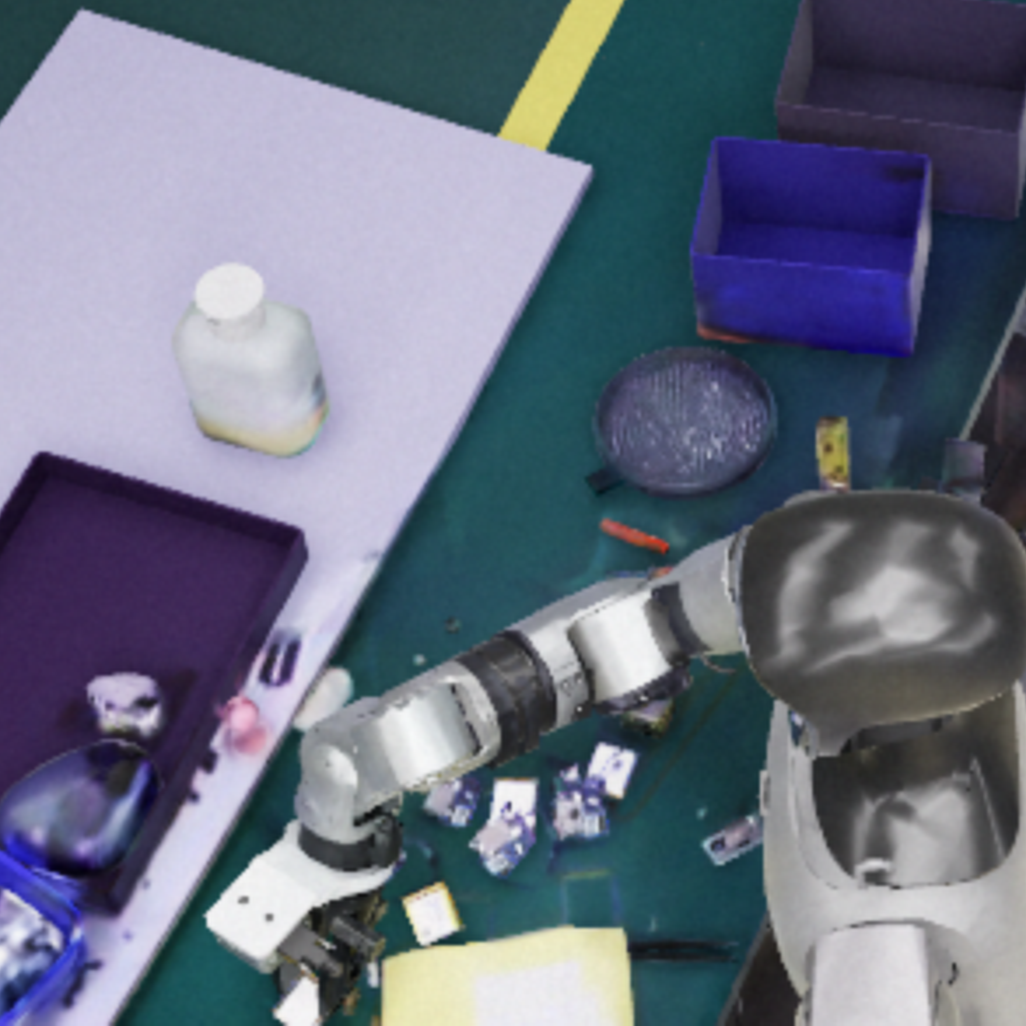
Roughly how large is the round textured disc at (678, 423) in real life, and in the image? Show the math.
Real span ~ 12.3 cm
Opposite edges: (592, 423), (776, 423)
Span in pixels = 776 - 592 = 184 px
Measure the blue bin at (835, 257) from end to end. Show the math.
Real span ~ 15.8 cm
Opposite edges: (694, 235), (927, 256)
Span in pixels = sqrt((927 - 694)**2 + (256 - 235)**2) = 234 px
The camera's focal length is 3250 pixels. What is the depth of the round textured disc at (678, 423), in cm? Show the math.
Distance = focal length * real span / span in pixels = 3250 * 12.3 / 184 = 217.3 cm
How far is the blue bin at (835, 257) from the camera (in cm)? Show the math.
Distance = focal length * real span / span in pixels = 3250 * 15.8 / 234 = 219.4 cm
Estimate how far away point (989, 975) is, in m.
1.647
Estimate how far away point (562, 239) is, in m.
2.281
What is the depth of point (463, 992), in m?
1.948
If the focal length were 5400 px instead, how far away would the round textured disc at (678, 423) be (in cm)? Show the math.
Distance = focal length * real span / span in pixels = 5400 * 12.3 / 184 = 361.0 cm
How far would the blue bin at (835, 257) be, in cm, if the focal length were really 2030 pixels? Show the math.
Distance = focal length * real span / span in pixels = 2030 * 15.8 / 234 = 137.1 cm
